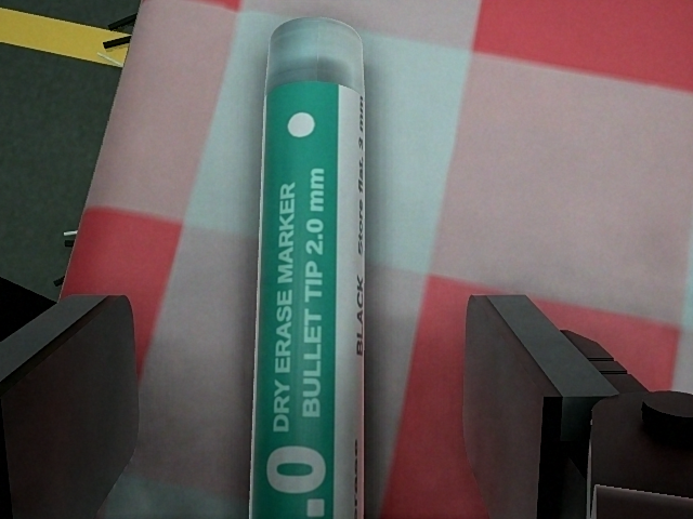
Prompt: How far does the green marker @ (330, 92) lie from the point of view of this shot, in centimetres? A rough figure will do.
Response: approx. 12cm

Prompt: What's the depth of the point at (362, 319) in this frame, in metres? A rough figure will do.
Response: approx. 0.11m

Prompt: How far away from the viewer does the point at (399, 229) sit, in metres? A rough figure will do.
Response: approx. 0.13m

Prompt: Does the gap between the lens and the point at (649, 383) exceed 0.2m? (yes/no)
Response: no

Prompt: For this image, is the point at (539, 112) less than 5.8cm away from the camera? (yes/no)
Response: no

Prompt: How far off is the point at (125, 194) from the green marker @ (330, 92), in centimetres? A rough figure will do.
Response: approx. 4cm

